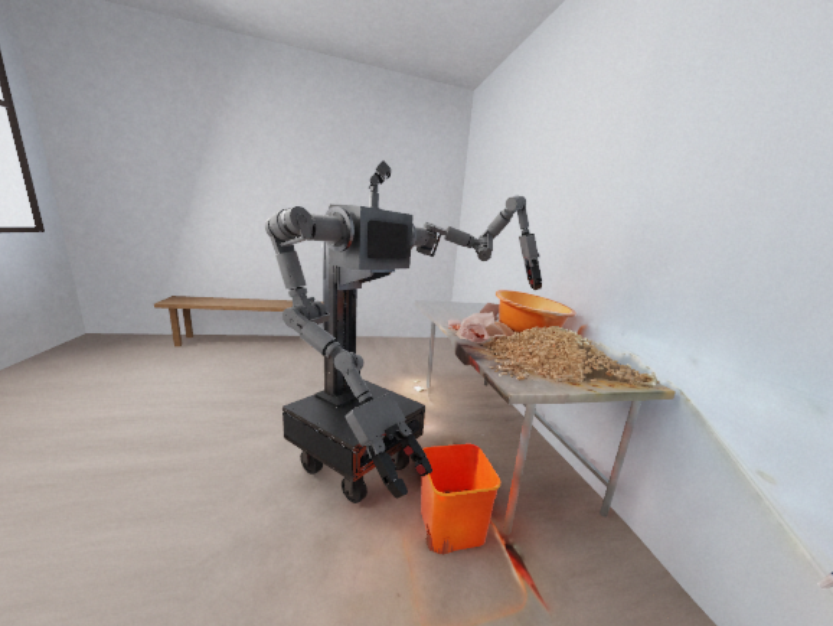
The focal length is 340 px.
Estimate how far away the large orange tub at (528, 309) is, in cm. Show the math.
Real size ≈ 46.3 cm
Edge pixels: (499, 311), (576, 311)
Size in pixels = 576 − 499 = 77 px
Distance from the camera = focal length × real size / size in pixels = 340 × 46.3 / 77 = 204.4 cm
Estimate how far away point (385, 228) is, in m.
1.429
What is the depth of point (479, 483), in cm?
164.9
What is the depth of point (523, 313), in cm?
198.2
